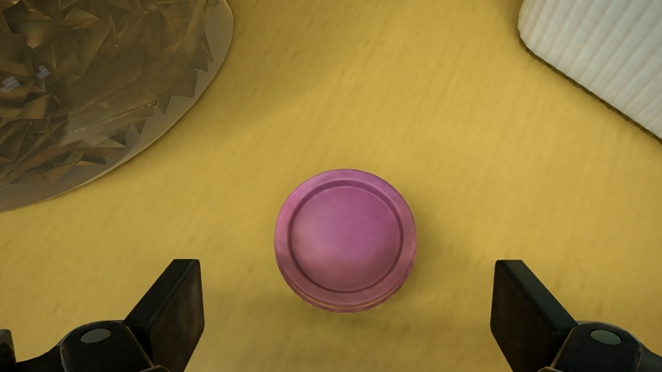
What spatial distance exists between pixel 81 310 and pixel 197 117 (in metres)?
0.10

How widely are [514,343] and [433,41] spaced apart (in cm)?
18.0

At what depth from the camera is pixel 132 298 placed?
21.7 centimetres

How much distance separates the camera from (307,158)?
0.24 meters

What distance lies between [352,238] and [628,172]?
0.484 feet

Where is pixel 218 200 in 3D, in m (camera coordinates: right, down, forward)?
(-0.052, 0.007, 0.232)

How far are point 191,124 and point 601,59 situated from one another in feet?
0.63

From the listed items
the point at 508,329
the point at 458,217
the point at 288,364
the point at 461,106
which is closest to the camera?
the point at 508,329

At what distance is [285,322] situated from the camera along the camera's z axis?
0.696 feet

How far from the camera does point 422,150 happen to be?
0.24m

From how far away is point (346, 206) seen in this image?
0.570 ft

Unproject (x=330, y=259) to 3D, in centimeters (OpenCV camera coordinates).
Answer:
(0.0, 2.4, 16.7)

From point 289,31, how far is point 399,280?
158mm

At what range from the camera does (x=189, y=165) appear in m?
0.24

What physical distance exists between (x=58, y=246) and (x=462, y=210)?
181 mm

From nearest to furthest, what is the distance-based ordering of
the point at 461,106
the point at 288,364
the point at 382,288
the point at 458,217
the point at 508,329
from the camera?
1. the point at 508,329
2. the point at 382,288
3. the point at 288,364
4. the point at 458,217
5. the point at 461,106

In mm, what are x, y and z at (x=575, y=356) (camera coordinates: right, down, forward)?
(42, 29, 86)

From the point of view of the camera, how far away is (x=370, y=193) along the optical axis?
0.17 metres

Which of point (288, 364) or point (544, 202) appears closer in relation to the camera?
point (288, 364)

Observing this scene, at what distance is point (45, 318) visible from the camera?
0.21 meters

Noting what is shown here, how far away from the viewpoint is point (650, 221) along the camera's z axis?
0.736 feet

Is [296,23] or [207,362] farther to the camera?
[296,23]

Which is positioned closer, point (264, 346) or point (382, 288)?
point (382, 288)
